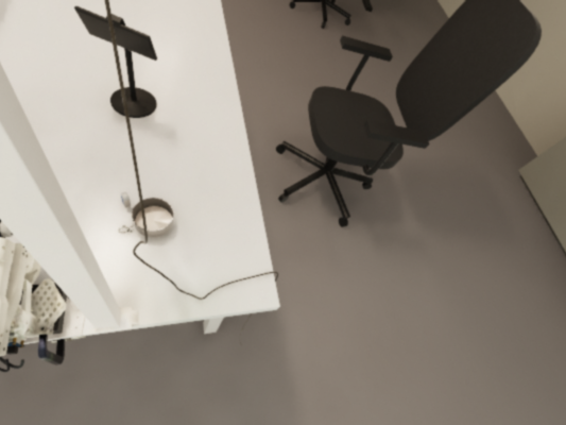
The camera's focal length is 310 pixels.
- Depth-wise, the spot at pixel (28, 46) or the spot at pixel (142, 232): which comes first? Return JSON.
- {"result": "spot at pixel (142, 232)"}
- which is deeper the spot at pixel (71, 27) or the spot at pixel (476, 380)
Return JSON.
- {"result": "spot at pixel (476, 380)"}
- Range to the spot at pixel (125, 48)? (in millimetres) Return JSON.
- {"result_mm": 673}
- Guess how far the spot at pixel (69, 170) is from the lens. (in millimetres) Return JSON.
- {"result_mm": 662}
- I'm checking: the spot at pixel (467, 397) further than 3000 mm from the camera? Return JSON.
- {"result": false}
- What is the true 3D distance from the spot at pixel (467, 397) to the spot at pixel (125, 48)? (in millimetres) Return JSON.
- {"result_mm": 1879}
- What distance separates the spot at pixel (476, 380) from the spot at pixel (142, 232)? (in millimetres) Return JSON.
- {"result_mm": 1693}
